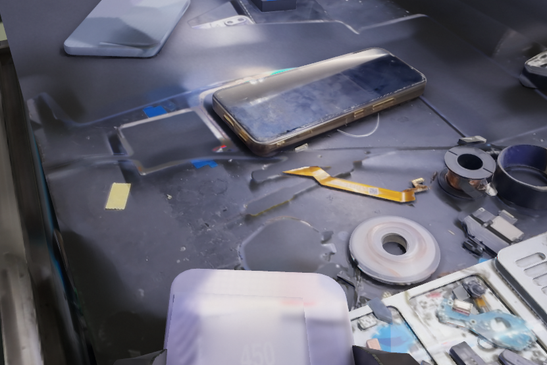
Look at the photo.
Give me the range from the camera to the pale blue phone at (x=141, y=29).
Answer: roughly 52cm
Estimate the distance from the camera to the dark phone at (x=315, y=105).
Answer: roughly 43cm
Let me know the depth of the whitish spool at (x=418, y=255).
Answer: roughly 33cm
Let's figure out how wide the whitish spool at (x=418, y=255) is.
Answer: roughly 5cm
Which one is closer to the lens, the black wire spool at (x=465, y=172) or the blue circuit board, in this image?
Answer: the blue circuit board
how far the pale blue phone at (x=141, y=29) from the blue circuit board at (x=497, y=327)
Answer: roughly 39cm
